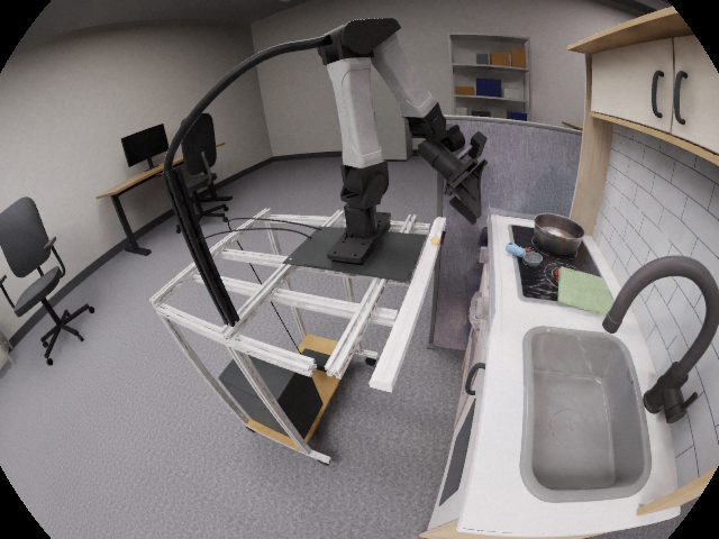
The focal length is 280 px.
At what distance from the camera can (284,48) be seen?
0.714ft

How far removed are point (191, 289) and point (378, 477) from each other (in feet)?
5.307

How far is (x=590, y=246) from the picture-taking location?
495 millimetres

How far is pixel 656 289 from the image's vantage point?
258 millimetres

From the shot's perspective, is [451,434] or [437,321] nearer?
[451,434]

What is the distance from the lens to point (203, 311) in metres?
1.466

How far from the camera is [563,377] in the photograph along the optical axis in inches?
13.06

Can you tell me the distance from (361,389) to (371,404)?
0.263 feet

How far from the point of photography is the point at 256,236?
7.246ft

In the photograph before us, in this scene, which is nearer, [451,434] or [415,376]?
[451,434]

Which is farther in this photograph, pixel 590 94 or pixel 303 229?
pixel 303 229

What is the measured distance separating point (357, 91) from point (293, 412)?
2.498ft

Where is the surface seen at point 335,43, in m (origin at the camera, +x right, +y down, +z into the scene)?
(-0.038, -0.360, 0.347)

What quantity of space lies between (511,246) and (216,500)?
1126 mm

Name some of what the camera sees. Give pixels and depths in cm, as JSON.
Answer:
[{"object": "cupboard door", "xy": [618, 98], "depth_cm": 26.3}, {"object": "green towel", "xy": [590, 295], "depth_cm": 35.6}, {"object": "dark metal container", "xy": [558, 225], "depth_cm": 52.4}]

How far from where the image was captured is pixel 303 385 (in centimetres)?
72.7

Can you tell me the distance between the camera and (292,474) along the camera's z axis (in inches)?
28.70

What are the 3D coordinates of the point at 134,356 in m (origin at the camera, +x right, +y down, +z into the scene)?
(-1.266, 0.489, 1.179)
